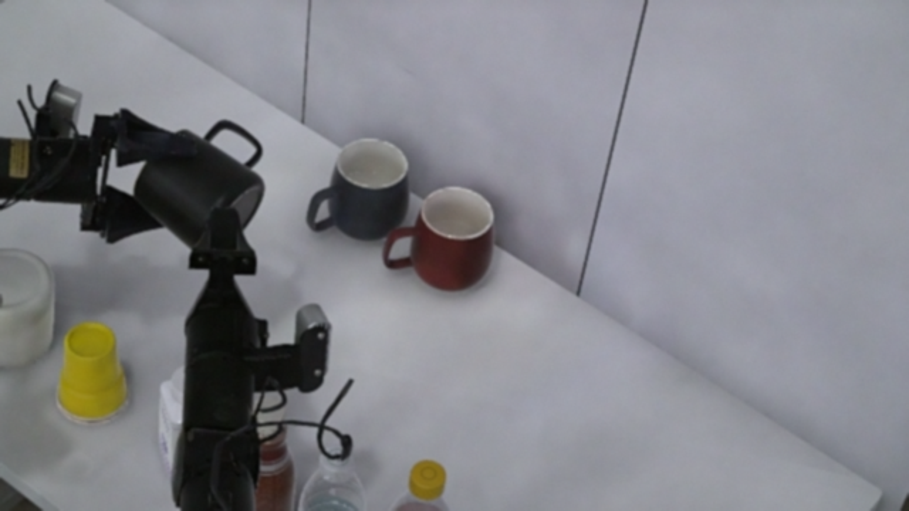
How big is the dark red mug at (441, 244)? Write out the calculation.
Actual size: about 11.3 cm
Edges: (424, 283), (466, 188)
Apparent size = sqrt((466 - 424)^2 + (283 - 188)^2) = 104 px
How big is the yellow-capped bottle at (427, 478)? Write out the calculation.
Actual size: about 3.4 cm
Edges: (427, 459), (427, 501)
Apparent size = 501 - 459 = 42 px
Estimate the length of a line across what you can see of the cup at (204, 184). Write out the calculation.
Actual size: about 12.0 cm
Edges: (164, 225), (254, 136)
Apparent size = sqrt((254 - 164)^2 + (225 - 136)^2) = 127 px
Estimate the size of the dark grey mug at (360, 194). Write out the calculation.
Actual size: about 11.3 cm
Edges: (352, 238), (371, 139)
Apparent size = sqrt((371 - 352)^2 + (238 - 139)^2) = 101 px
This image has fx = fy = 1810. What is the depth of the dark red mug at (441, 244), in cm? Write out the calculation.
Depth = focal length * actual size / apparent size = 1810 * 11.3 / 104 = 196.7 cm
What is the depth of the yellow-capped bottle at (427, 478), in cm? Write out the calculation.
Depth = focal length * actual size / apparent size = 1810 * 3.4 / 42 = 146.5 cm
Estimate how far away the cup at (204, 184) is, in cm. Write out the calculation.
Depth = focal length * actual size / apparent size = 1810 * 12.0 / 127 = 171.0 cm
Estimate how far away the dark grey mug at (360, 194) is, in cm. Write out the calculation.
Depth = focal length * actual size / apparent size = 1810 * 11.3 / 101 = 202.5 cm
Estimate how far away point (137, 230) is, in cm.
170.5
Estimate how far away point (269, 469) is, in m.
1.667
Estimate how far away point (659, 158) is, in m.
1.810
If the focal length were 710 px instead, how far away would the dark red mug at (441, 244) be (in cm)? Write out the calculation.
Depth = focal length * actual size / apparent size = 710 * 11.3 / 104 = 77.1 cm
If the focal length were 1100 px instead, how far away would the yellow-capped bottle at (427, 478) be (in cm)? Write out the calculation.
Depth = focal length * actual size / apparent size = 1100 * 3.4 / 42 = 89.0 cm
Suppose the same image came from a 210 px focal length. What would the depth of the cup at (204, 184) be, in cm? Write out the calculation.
Depth = focal length * actual size / apparent size = 210 * 12.0 / 127 = 19.8 cm
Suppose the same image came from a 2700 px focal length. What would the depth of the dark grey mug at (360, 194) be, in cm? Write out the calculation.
Depth = focal length * actual size / apparent size = 2700 * 11.3 / 101 = 302.1 cm
